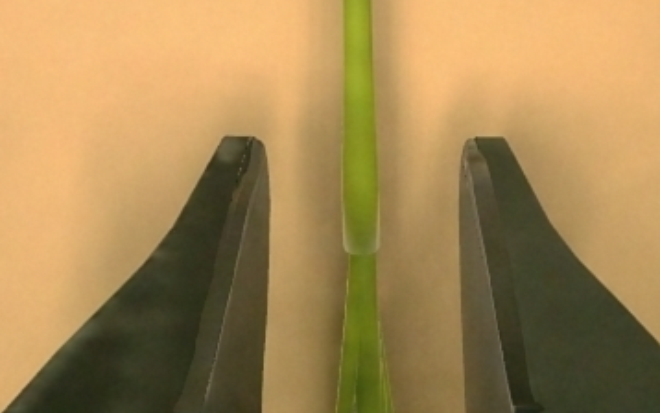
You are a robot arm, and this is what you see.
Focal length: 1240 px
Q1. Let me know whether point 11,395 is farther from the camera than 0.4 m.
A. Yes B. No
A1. B. No

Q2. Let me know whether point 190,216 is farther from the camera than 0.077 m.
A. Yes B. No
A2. A. Yes

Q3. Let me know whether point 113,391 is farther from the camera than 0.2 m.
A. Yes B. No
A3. B. No

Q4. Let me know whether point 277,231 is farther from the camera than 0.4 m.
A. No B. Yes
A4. A. No

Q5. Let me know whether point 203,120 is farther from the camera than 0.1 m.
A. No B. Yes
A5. B. Yes

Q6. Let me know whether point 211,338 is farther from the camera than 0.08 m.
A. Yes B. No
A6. A. Yes

